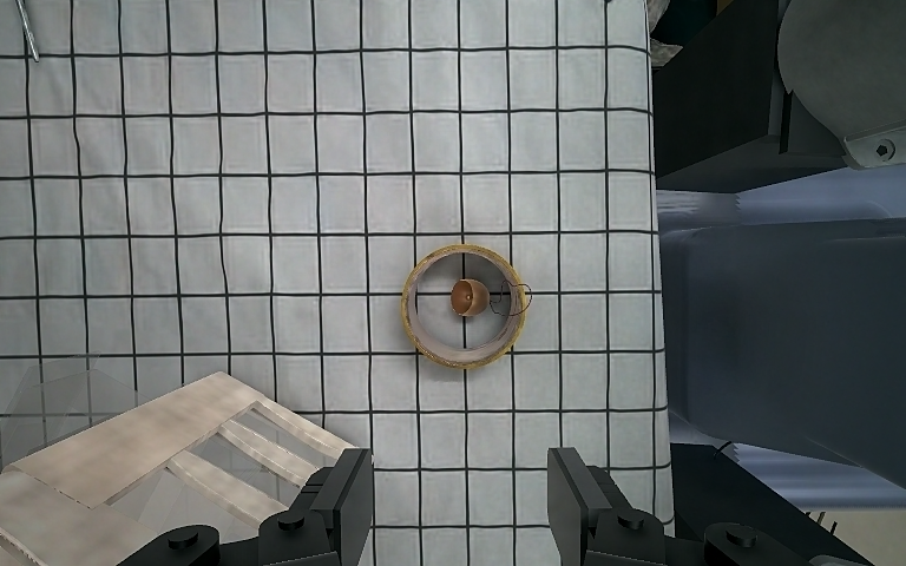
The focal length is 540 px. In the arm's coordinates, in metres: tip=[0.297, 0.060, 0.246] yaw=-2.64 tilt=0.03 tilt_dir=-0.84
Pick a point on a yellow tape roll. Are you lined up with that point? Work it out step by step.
Yellow tape roll: at (463, 359)
Going straight down, the gripper lands at: (459, 334)
Gap right in the image ≈ 0.002 m
Gap up in the image ≈ -0.011 m
Image right, in the arm's axes = (cos(yaw), sin(yaw)) = (cos(-2.64), sin(-2.64)) = (-0.877, -0.481)
Image up, in the arm's axes = (-sin(yaw), cos(yaw)) = (0.481, -0.877)
Move = gap right × image right + gap up × image up = 0.002 × (-0.877, -0.481) + (-0.011) × (0.481, -0.877) = (-0.007, 0.009) m
Goal = tip + move = (0.297, 0.060) + (-0.007, 0.009) = (0.290, 0.069) m
Length of the move = √((-0.007)² + 0.009²) = 0.011 m
Lined up (within 0.02 m)? 0.011 < 0.02, so yes
